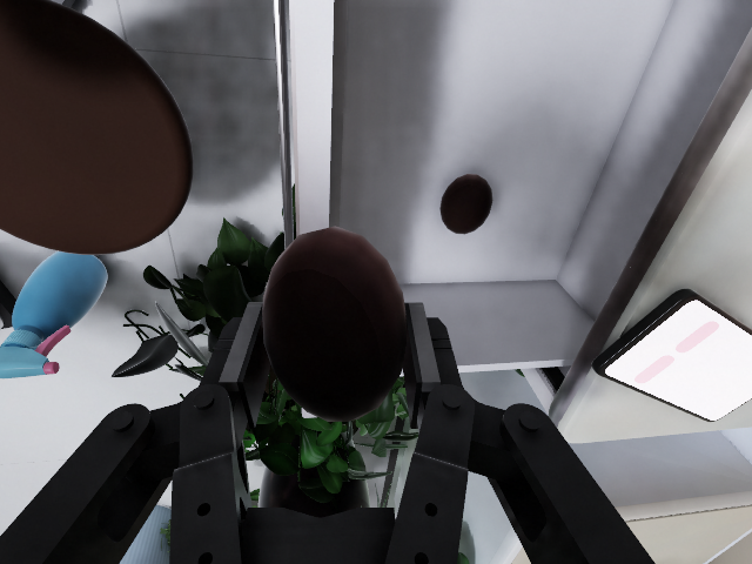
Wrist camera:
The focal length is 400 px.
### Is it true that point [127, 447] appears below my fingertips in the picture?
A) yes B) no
A

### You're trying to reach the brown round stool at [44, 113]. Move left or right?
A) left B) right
A

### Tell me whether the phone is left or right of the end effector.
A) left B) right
B

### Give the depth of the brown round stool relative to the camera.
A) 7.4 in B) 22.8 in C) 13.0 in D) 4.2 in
C

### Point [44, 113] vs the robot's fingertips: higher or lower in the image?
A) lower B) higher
B

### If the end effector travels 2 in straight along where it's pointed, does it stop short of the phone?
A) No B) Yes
B

